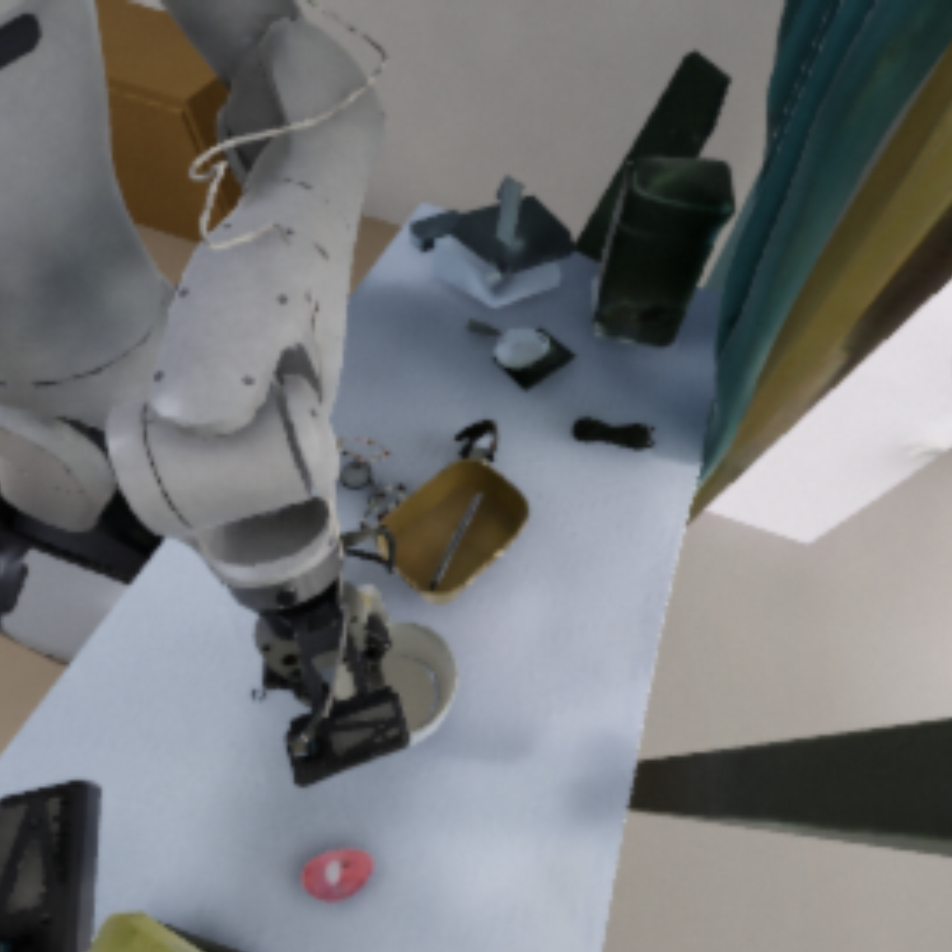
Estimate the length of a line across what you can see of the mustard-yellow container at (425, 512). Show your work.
Real span ≈ 12.4 cm
Edges: (416, 490), (489, 563)
Span in the image = √((489 - 416)² + (563 - 490)²) = 103 px
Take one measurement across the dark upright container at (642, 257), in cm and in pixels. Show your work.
Real span ≈ 13.7 cm
Edges: (609, 234), (706, 262)
Span in the image = √((706 - 609)² + (262 - 234)²) = 101 px
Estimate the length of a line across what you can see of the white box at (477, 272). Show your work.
Real span ≈ 18.4 cm
Edges: (434, 261), (542, 290)
Span in the image = √((542 - 434)² + (290 - 261)²) = 112 px
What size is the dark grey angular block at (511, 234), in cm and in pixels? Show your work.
Real span ≈ 12.4 cm
Edges: (483, 206), (542, 265)
Span in the image = √((542 - 483)² + (265 - 206)²) = 83 px
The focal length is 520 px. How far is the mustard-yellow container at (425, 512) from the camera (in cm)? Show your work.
Depth = focal length × real span / span in the image = 520 × 12.4 / 103 = 62.6 cm
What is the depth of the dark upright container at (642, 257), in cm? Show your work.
Depth = focal length × real span / span in the image = 520 × 13.7 / 101 = 70.5 cm
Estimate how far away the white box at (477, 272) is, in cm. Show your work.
Depth = focal length × real span / span in the image = 520 × 18.4 / 112 = 85.4 cm
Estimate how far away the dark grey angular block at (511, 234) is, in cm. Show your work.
Depth = focal length × real span / span in the image = 520 × 12.4 / 83 = 77.7 cm
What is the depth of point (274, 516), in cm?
35.2
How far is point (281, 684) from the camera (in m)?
0.40
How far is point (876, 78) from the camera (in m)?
0.35
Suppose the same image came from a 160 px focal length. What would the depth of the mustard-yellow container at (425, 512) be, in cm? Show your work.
Depth = focal length × real span / span in the image = 160 × 12.4 / 103 = 19.3 cm
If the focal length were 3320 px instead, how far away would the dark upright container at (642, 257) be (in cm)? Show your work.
Depth = focal length × real span / span in the image = 3320 × 13.7 / 101 = 450.3 cm
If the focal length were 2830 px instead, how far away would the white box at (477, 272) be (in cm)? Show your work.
Depth = focal length × real span / span in the image = 2830 × 18.4 / 112 = 464.9 cm
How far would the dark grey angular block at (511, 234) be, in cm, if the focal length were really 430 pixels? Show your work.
Depth = focal length × real span / span in the image = 430 × 12.4 / 83 = 64.2 cm
